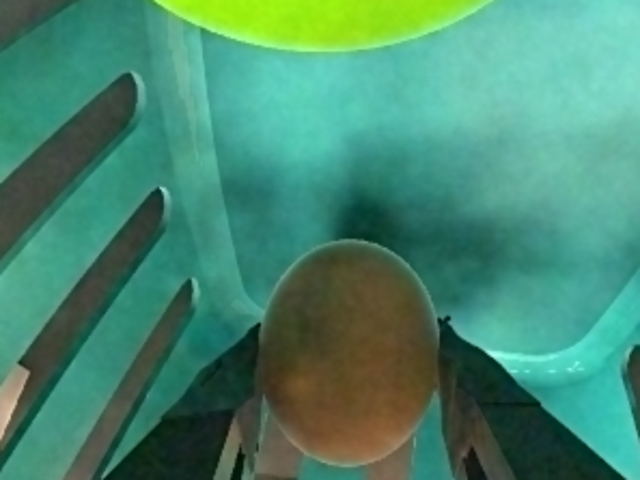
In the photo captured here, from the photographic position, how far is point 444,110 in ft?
0.340

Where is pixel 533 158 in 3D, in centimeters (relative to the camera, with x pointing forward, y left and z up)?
(10.7, -4.1, 1.6)

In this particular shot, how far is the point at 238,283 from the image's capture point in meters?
0.155

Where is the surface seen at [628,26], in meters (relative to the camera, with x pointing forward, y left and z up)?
(0.083, -0.051, 0.036)

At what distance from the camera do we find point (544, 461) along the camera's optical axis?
77mm

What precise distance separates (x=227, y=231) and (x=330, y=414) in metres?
0.057

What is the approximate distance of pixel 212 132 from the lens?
0.117 m

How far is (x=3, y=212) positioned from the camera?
6.06 inches

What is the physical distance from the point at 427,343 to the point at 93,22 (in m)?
0.078

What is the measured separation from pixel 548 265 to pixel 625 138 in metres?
0.040

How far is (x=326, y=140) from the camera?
11.4 centimetres

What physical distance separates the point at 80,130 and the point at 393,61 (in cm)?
7.3

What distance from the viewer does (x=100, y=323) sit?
111mm

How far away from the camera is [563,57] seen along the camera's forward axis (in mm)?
90

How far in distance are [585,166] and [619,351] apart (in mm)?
63

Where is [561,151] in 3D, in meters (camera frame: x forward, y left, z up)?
(0.105, -0.046, 0.017)

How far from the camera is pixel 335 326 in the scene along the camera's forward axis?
0.094 metres
